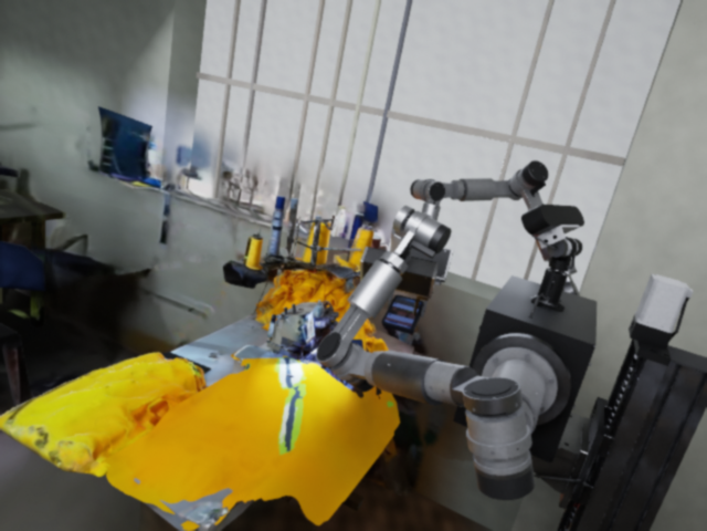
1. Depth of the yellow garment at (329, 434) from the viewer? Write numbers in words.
One hundred twenty-seven centimetres.
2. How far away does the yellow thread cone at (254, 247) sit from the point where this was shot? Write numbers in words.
One hundred sixty centimetres.
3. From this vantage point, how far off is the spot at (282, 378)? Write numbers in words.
One hundred thirty-five centimetres.
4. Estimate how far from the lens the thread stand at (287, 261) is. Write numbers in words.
One hundred seventy-eight centimetres.
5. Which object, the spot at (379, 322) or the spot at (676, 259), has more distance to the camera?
The spot at (379, 322).
